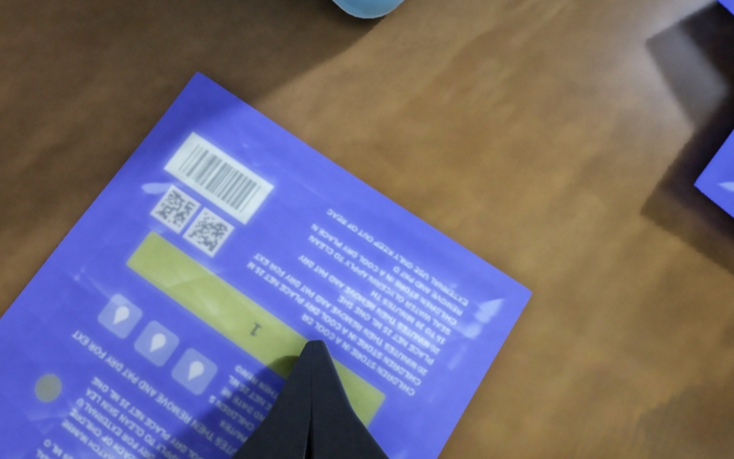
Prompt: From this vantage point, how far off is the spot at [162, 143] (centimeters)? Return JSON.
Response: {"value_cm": 11.6}

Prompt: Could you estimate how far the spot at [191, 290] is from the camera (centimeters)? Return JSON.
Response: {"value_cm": 10.9}

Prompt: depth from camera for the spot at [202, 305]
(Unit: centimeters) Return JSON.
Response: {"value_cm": 10.9}

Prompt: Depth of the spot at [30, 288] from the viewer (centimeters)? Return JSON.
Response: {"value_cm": 10.8}

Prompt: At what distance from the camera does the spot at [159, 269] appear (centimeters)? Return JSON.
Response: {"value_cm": 10.9}

